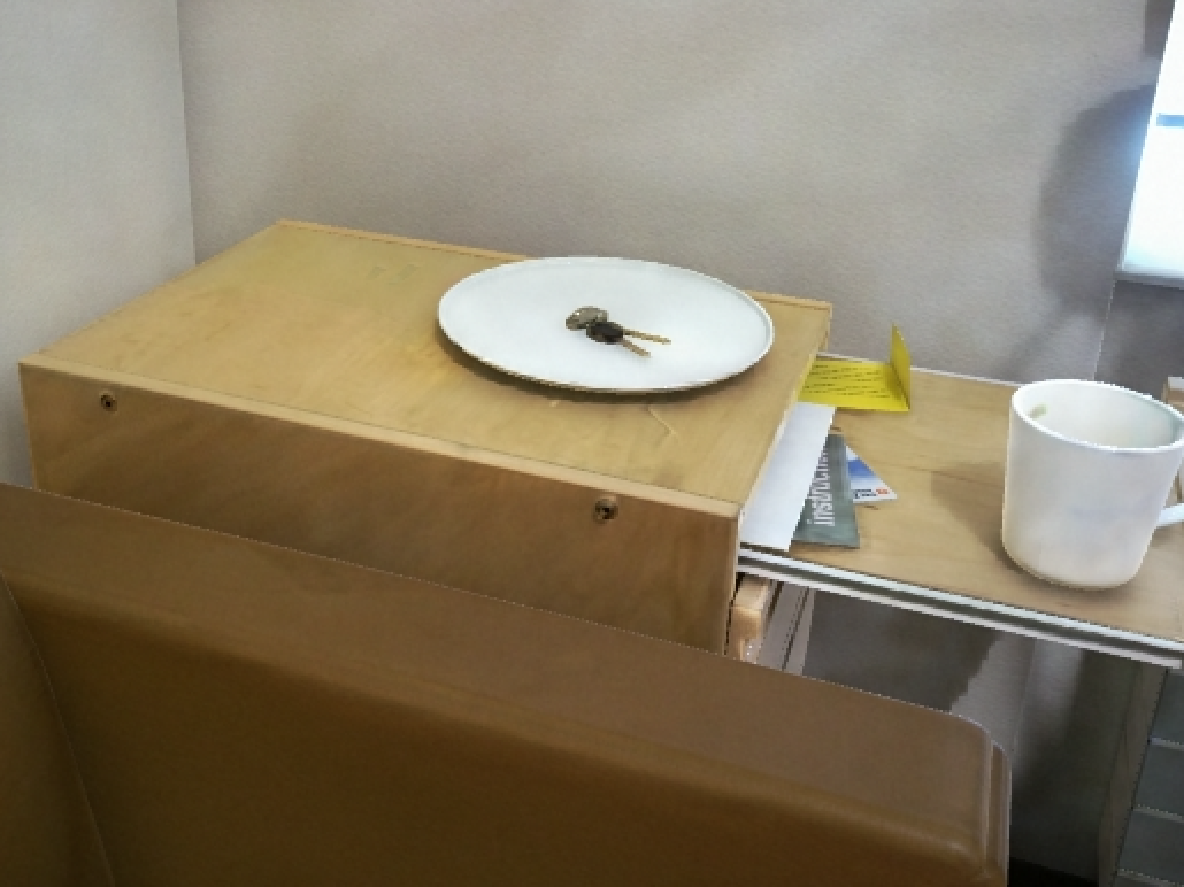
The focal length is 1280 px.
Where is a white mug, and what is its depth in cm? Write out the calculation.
Position in the image: (1100, 515)
Endpoints: (1093, 590), (1107, 384)
Size in the image = √((1107 - 1093)² + (590 - 384)²) = 206 px
Physical size ≈ 12.8 cm
Depth = focal length × physical size / size in the image = 1280 × 12.8 / 206 = 79.5 cm
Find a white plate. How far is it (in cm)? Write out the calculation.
Position in the image: (706, 332)
Endpoints: (439, 325), (771, 325)
Size in the image = 771 - 439 = 332 px
Physical size ≈ 26.4 cm
Depth = focal length × physical size / size in the image = 1280 × 26.4 / 332 = 101.8 cm
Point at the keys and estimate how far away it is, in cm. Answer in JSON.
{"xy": [596, 332], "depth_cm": 99.6}
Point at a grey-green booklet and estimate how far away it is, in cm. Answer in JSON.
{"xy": [831, 511], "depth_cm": 84.0}
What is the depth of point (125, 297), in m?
1.38
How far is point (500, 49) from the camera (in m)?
1.25
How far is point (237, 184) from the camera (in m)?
1.43
